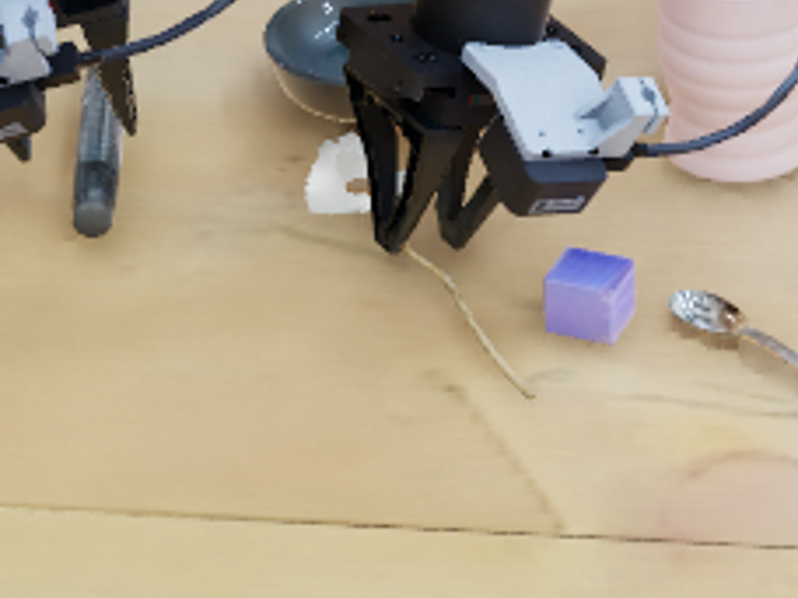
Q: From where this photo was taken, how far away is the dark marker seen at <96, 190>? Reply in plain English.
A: 269 centimetres or so.
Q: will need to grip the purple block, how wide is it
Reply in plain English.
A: It measures about 4 centimetres.
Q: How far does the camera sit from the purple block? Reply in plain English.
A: The depth is 261 centimetres.
